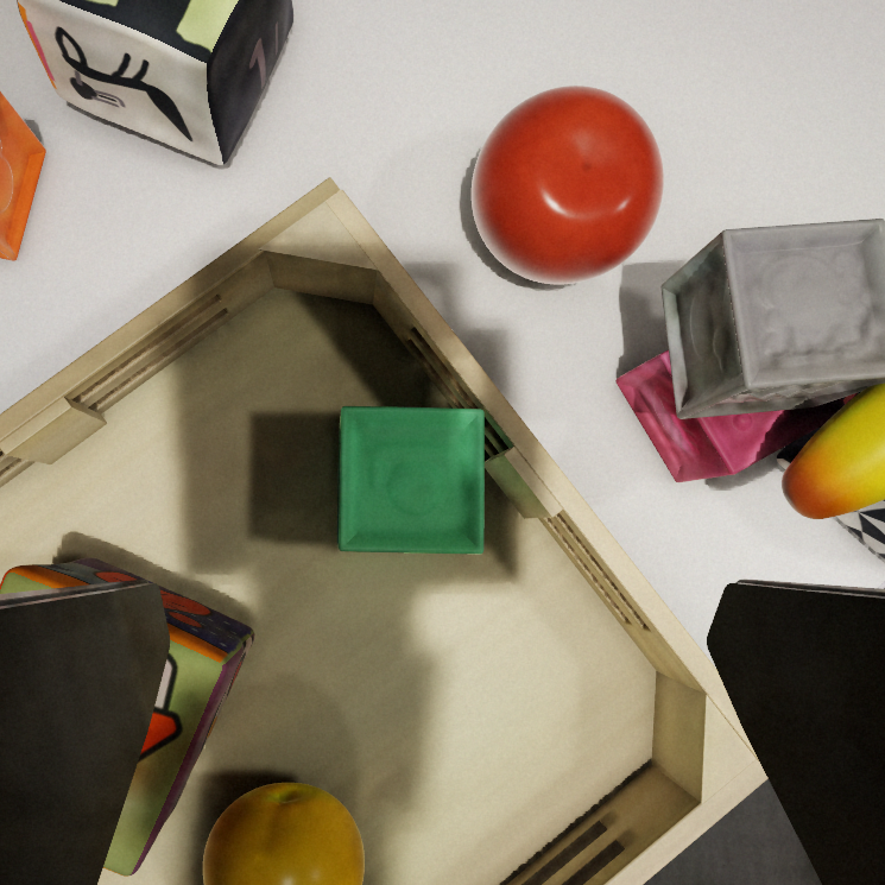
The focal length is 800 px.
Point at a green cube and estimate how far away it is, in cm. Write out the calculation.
Position in the image: (411, 481)
Opposite edges: (337, 478), (484, 481)
Size in the image = sqrt((484 - 337)**2 + (481 - 478)**2) = 147 px
Physical size ~ 5.5 cm
Distance from the camera = focal length * physical size / size in the image = 800 * 5.5 / 147 = 29.9 cm
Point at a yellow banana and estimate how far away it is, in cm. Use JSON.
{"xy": [854, 446], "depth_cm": 26.4}
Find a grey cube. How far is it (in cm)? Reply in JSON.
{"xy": [814, 311], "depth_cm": 25.9}
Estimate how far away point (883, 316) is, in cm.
26.0
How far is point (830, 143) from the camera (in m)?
0.38
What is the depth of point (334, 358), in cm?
35.5
